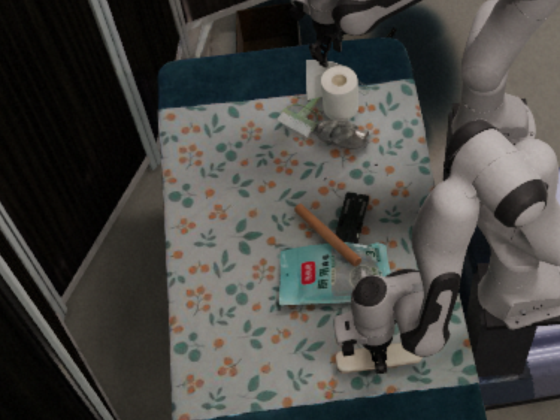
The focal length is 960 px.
[INFO] true distance point [400, 220] to the white toilet paper roll located at [323, 85]: 1.4 feet.
[INFO] distance from camera to the white toilet paper roll located at [323, 85]: 8.3 feet.
[INFO] further back: point [282, 242] or point [64, 112]: Point [64, 112].
[INFO] depth reading for point [400, 220]: 8.0 feet.
